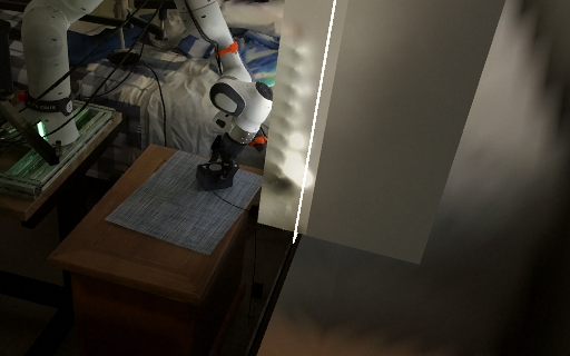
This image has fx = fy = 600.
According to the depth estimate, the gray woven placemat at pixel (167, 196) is 1.85m from the camera.
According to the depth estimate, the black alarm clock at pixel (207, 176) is 1.86m from the camera.
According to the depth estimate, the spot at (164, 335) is 1.67m from the camera.
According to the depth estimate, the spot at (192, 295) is 1.52m from the camera.
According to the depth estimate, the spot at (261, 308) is 2.35m from the camera.
